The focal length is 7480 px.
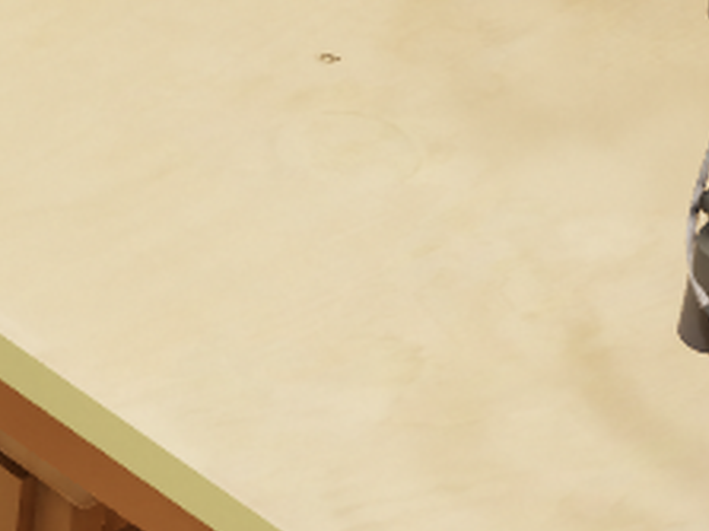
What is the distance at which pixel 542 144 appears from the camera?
4.381 m

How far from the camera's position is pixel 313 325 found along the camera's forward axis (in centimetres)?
421.4

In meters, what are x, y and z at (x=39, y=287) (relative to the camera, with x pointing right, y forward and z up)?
(-0.177, 4.216, -0.013)

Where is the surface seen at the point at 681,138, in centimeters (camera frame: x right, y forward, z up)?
(19.3, 440.1, 7.5)

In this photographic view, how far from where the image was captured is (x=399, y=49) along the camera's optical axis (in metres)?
4.446

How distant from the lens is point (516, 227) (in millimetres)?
4311

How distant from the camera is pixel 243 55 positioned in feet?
14.513

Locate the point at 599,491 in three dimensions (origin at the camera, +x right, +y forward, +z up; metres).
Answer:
(0.135, 4.117, -0.124)

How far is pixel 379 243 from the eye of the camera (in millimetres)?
4285

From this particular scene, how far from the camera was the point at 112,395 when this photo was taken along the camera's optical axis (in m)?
4.142

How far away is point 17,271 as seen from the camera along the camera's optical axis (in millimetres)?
4226

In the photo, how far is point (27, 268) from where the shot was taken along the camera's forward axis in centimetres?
423.0
